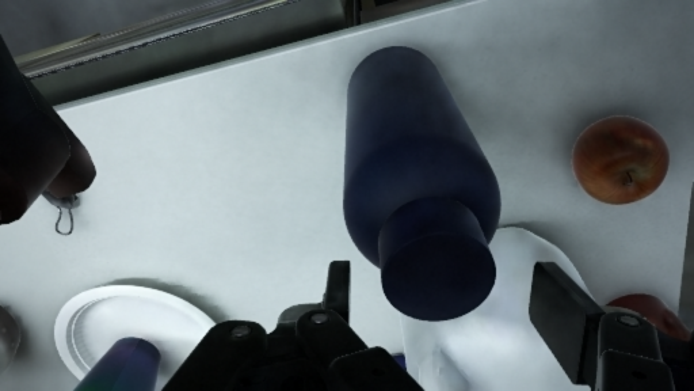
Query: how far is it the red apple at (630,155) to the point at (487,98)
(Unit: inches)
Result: ~4.2 inches
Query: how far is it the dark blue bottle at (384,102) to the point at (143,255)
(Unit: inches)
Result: ~12.0 inches
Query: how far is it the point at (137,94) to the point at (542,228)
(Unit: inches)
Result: ~14.0 inches
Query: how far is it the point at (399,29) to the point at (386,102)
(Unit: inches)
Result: ~4.7 inches
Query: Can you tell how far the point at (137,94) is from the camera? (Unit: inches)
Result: ~14.7 inches
